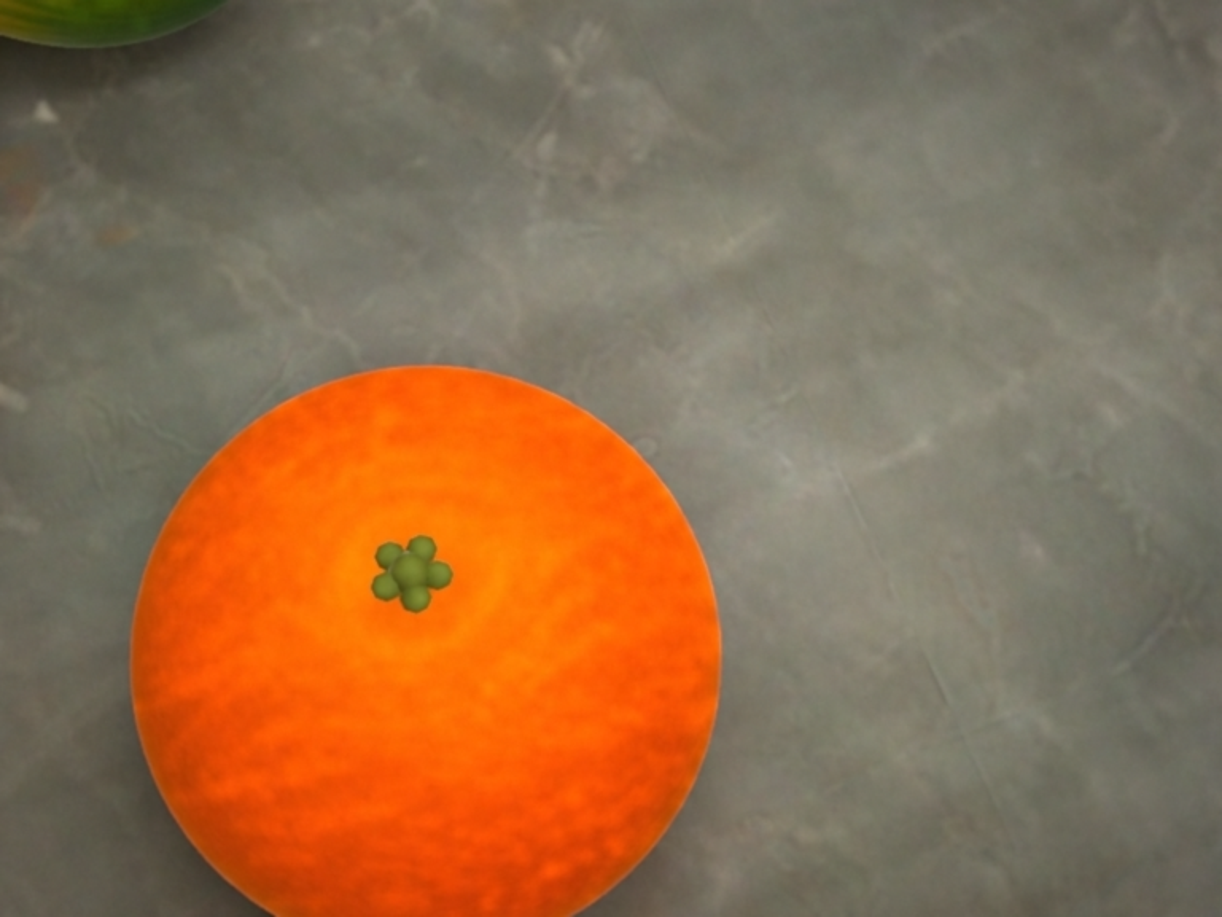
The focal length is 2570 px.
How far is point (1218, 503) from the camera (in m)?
0.38
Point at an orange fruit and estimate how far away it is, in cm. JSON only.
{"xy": [439, 577], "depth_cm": 30.5}
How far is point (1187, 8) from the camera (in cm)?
41.3
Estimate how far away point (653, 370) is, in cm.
38.9
